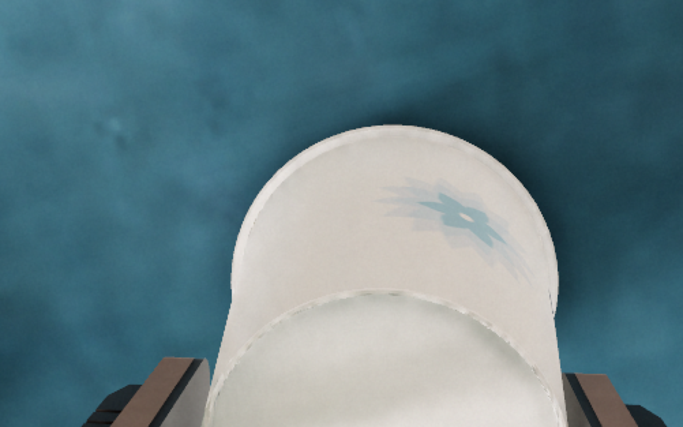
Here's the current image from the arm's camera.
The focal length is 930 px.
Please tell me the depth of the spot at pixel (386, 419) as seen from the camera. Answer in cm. I'd say 13.4 cm.
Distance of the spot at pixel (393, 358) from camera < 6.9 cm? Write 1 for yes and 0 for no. 0
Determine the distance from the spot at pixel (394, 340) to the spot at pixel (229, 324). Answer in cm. My estimate is 3.3 cm.
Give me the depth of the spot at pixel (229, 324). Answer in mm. That's 152 mm.
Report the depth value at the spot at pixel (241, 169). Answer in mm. Estimated at 212 mm.
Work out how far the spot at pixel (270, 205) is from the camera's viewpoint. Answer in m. Its depth is about 0.199 m.
